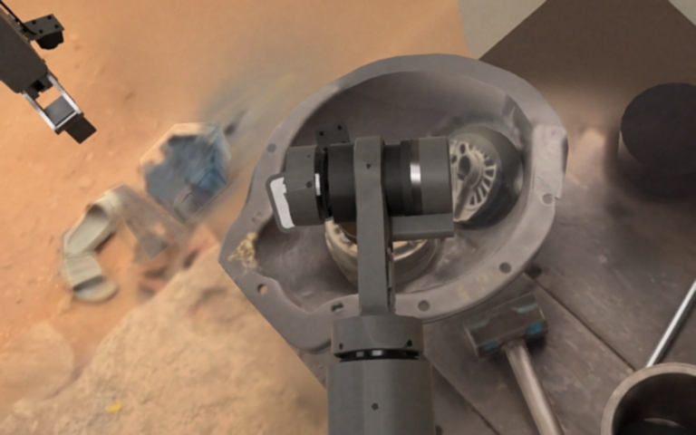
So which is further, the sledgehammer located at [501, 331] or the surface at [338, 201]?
The sledgehammer located at [501, 331].
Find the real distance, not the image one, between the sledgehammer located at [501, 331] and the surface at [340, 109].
About 29.4cm.
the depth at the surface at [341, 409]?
About 42.4cm.
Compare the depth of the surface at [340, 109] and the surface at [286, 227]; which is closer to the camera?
The surface at [286, 227].
